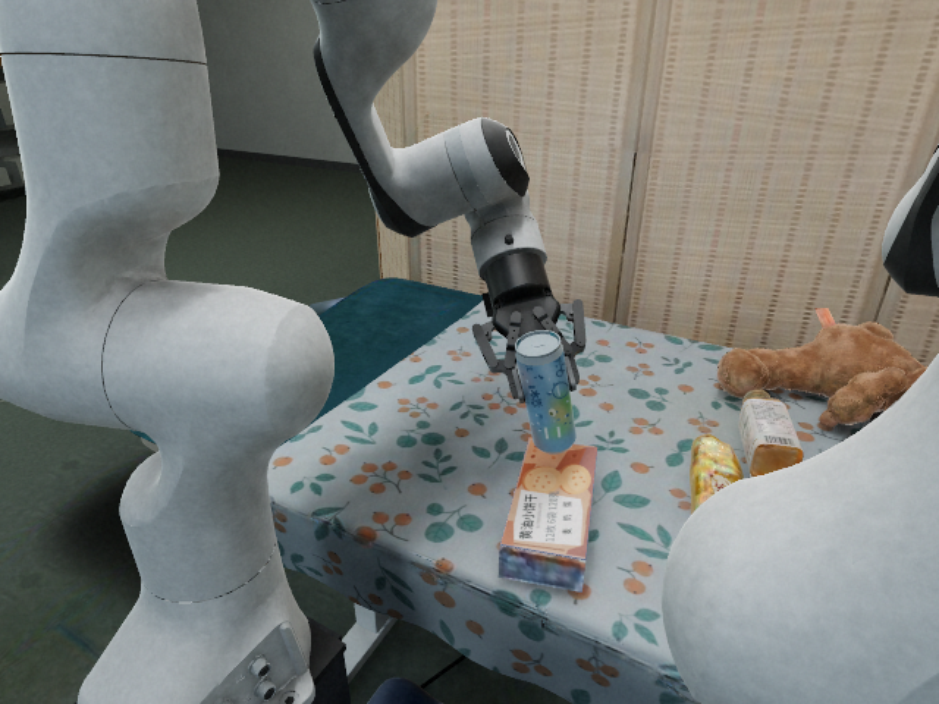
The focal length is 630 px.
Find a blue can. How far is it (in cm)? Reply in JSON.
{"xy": [545, 370], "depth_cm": 68.7}
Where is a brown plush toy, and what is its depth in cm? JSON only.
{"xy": [881, 371], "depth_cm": 90.0}
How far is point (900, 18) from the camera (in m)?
1.007
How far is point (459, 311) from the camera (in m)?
1.326
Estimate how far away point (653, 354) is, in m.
1.158
